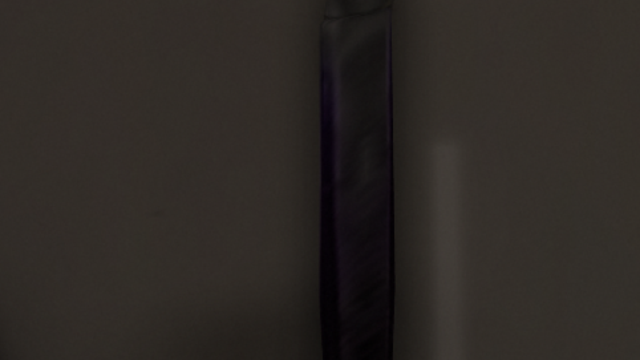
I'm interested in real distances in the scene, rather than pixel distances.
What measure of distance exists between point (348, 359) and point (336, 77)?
0.056 metres

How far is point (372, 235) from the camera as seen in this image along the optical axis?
0.602 ft

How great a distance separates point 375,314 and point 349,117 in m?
0.039

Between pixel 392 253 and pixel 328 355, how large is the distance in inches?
0.95

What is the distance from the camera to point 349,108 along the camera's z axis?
0.183 meters

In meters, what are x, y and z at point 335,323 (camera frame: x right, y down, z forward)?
(0.003, 0.029, 0.184)

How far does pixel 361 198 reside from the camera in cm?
18.3

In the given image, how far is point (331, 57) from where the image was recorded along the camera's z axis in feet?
0.607

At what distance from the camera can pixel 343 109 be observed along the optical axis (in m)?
0.184

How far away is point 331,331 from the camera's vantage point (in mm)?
184

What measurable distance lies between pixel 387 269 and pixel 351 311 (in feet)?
0.036

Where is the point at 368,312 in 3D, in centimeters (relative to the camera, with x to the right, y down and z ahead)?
(1.0, 2.6, 18.3)

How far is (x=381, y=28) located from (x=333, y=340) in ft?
0.205

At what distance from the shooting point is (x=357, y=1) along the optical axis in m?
0.184

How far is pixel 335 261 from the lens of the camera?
184 millimetres

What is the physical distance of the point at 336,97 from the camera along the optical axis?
7.25 inches

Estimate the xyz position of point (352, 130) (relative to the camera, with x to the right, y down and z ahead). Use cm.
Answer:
(0.6, -1.0, 18.3)
